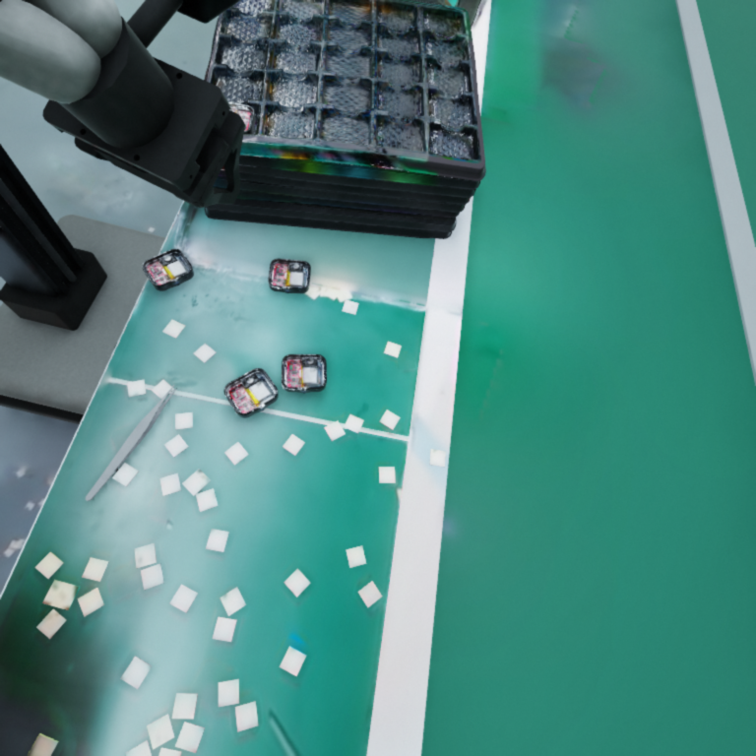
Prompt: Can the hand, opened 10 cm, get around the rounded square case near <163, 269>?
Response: Yes

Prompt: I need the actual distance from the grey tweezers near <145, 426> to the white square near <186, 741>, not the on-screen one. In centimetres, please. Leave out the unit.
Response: 24.5

